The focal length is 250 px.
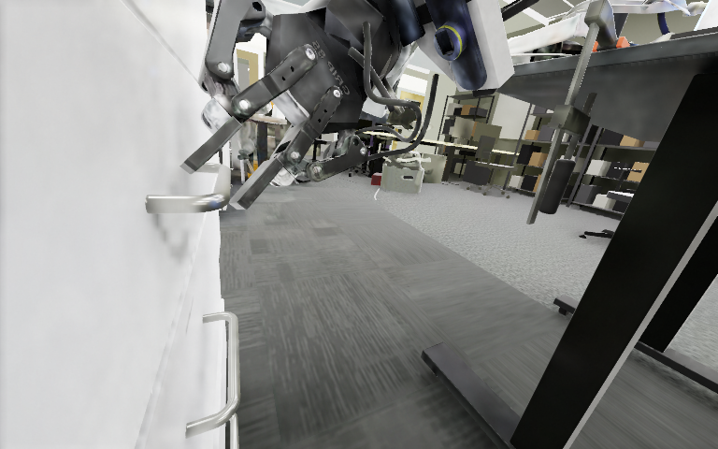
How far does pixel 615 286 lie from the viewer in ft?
1.21

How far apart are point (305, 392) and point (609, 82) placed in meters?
0.87

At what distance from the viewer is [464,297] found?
114.9 cm

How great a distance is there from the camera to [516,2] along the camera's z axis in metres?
0.17

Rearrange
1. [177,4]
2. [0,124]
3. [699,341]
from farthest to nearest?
[699,341], [177,4], [0,124]

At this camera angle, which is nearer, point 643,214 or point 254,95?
point 254,95

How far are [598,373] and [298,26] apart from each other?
0.60 meters

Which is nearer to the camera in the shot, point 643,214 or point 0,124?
point 0,124

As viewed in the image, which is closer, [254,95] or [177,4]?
[254,95]

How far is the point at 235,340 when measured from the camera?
0.693 ft

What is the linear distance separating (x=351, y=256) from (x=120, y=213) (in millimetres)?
1320

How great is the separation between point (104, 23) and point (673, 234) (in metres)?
0.54

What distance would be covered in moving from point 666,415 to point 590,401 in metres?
0.66

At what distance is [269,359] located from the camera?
72.0 cm

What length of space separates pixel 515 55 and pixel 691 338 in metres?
1.59

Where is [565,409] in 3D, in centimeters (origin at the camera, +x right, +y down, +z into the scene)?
(36.1, 32.3, 43.3)

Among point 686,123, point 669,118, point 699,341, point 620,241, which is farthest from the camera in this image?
point 699,341

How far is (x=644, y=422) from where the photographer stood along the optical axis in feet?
2.26

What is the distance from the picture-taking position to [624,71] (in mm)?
322

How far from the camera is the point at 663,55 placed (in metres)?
0.27

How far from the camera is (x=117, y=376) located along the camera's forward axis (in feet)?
0.23

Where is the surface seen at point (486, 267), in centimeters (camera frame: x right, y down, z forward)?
(76.2, 25.9, 147.7)

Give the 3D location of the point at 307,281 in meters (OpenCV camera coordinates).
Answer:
(-0.233, 0.254, 1.111)
